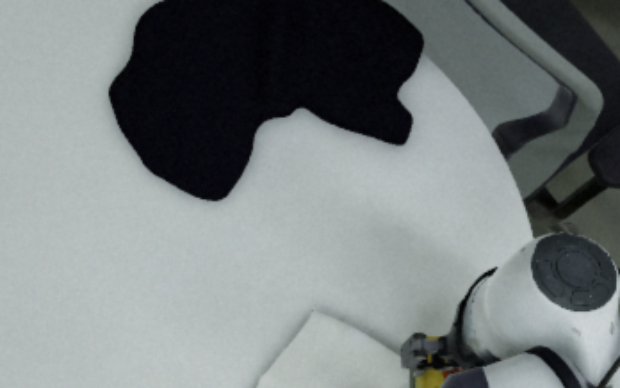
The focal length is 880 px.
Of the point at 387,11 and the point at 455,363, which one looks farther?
the point at 387,11

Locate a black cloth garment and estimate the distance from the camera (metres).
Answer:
(334, 47), 1.160 metres

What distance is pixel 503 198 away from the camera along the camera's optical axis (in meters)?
1.17

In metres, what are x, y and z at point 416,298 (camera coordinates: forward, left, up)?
(1.129, -0.137, -0.135)

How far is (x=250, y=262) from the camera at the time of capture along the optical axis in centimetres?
112.5

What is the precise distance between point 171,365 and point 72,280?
159 mm

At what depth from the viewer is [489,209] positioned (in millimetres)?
1166

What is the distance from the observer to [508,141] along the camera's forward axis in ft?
3.88

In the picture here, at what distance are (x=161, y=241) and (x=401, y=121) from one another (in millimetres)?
339

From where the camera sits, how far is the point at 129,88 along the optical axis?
113.5 cm

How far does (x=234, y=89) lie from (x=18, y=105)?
0.871 ft

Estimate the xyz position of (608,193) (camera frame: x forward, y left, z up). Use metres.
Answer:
(1.974, -0.684, 0.004)

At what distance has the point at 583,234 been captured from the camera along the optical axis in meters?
1.95

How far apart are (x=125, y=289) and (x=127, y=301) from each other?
0.02 meters

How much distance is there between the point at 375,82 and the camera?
1153 mm

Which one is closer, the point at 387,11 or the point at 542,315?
the point at 542,315

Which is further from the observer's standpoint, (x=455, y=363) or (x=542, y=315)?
(x=455, y=363)

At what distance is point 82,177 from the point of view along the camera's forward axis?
3.725 feet
